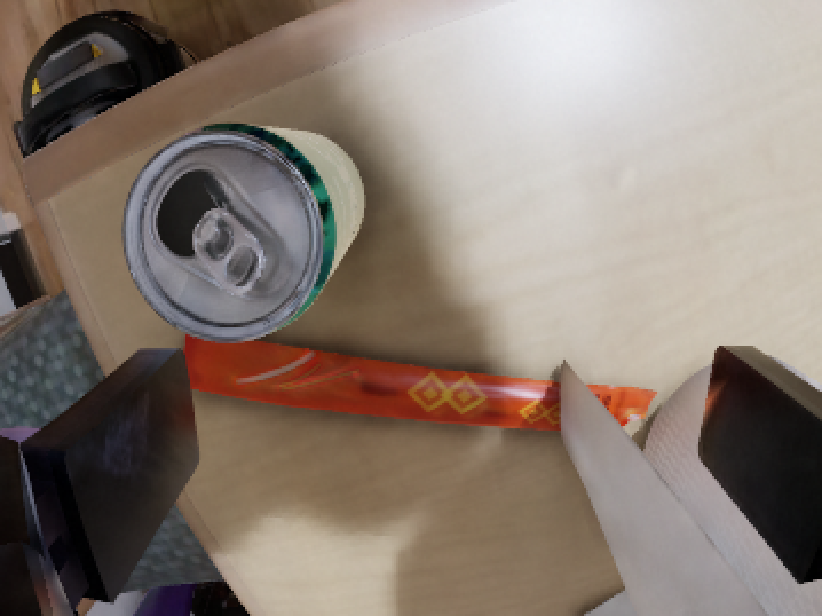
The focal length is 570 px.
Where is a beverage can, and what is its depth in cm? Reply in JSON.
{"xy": [195, 204], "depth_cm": 19.0}
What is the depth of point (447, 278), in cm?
24.4
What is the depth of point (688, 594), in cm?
12.0
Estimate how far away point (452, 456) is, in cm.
26.1
